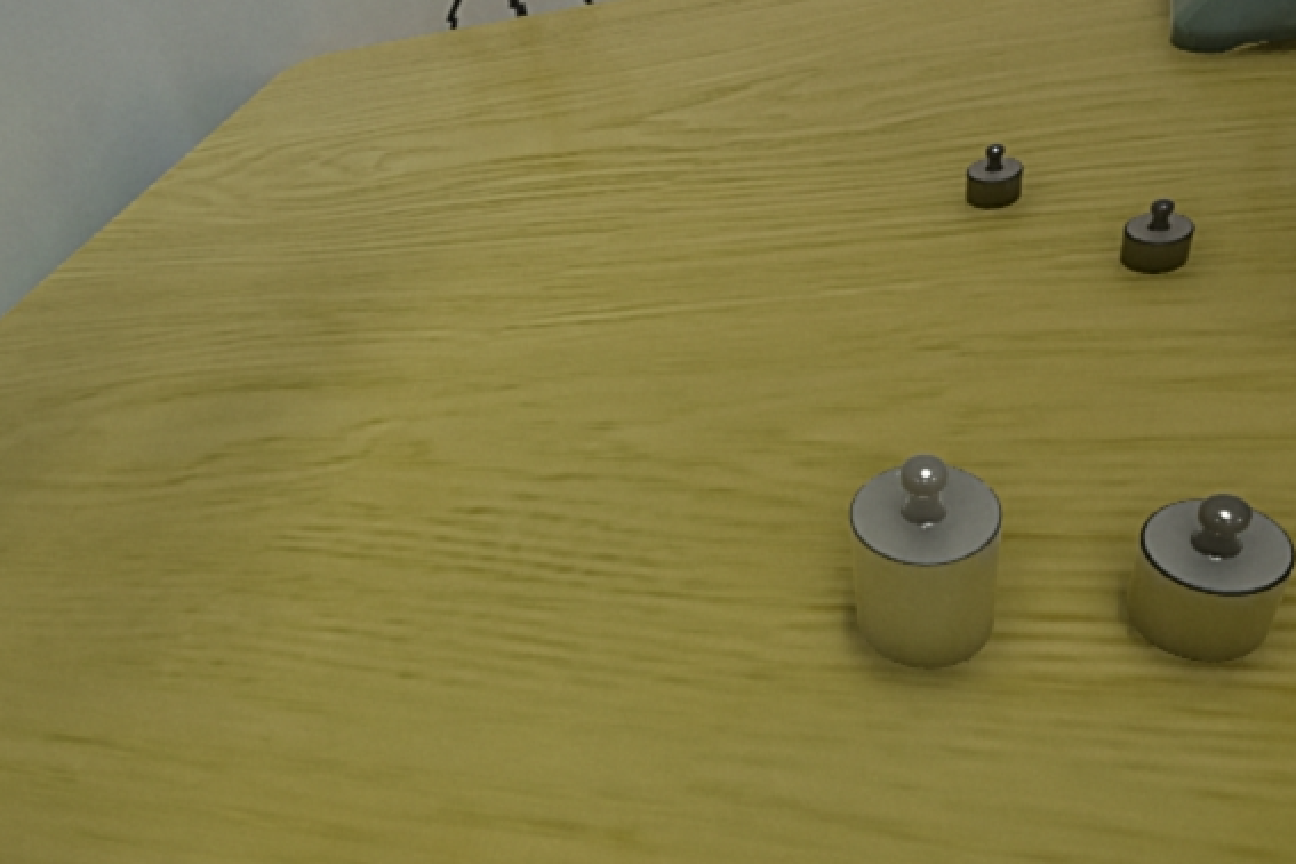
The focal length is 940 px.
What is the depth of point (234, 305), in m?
0.334
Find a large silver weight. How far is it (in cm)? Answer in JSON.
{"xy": [917, 533], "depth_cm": 14.8}
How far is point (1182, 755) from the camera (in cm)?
14.1
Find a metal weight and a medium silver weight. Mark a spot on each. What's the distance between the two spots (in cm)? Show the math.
Metal weight: at (1169, 250), depth ≈ 21.8 cm
Medium silver weight: at (1205, 568), depth ≈ 14.3 cm
Difference across the image ≈ 8.0 cm
Depth difference = 21.8 − 14.3 = 7.5 cm
Straight-line distance = √(difference across the image² + depth difference²) = √(8.0² + 7.5²) = 11.0 cm
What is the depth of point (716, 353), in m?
0.243
